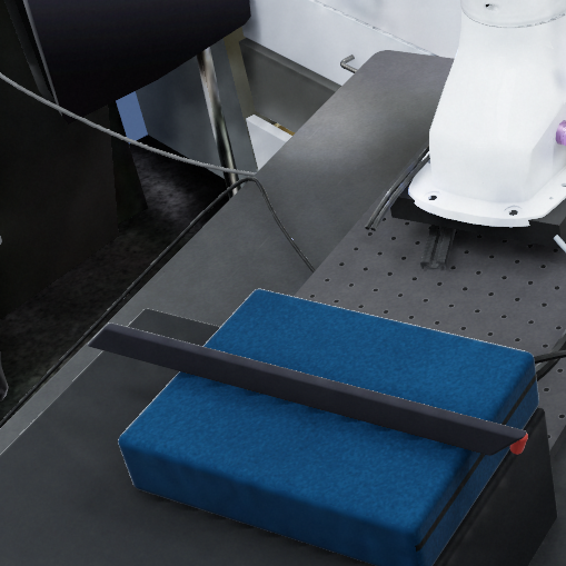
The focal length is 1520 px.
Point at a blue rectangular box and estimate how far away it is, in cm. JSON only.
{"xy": [235, 456], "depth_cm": 98.3}
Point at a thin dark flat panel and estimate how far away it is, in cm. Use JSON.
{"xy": [229, 365], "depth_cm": 102.3}
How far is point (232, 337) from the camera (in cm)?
108.1
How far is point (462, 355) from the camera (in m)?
1.03
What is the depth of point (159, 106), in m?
3.08
